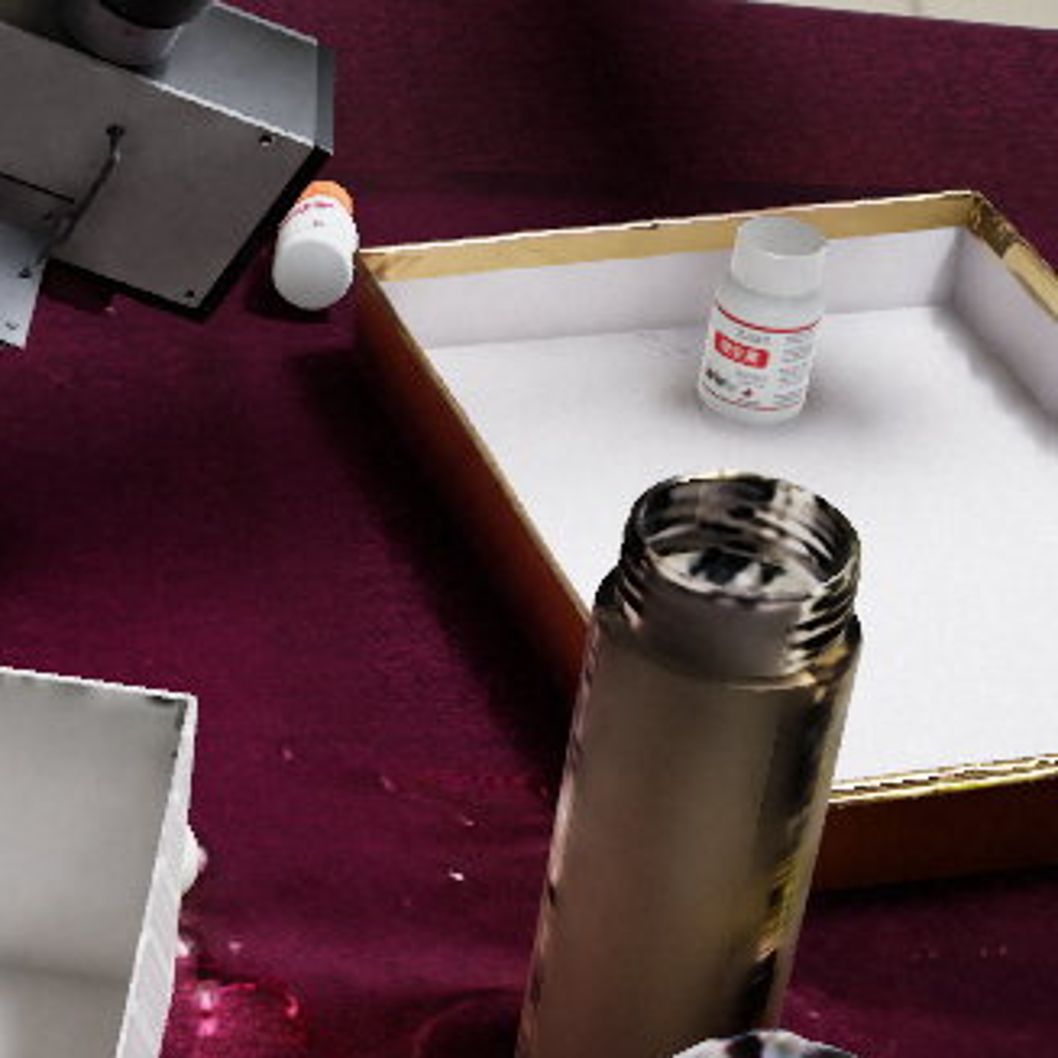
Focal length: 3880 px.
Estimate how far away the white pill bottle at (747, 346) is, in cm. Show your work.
True size: about 3.5 cm
Opposite edges: (708, 339), (811, 359)
Size in the image = sqrt((811 - 708)^2 + (359 - 339)^2) = 105 px
Depth = focal length * true size / size in the image = 3880 * 3.5 / 105 = 129.3 cm
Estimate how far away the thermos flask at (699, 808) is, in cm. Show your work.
True size: about 6.4 cm
Opposite edges: (563, 784), (821, 831)
Size in the image = sqrt((821 - 563)^2 + (831 - 784)^2) = 262 px
Depth = focal length * true size / size in the image = 3880 * 6.4 / 262 = 94.8 cm
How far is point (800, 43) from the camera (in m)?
1.56
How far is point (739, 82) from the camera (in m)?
1.53
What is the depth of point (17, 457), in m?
1.27
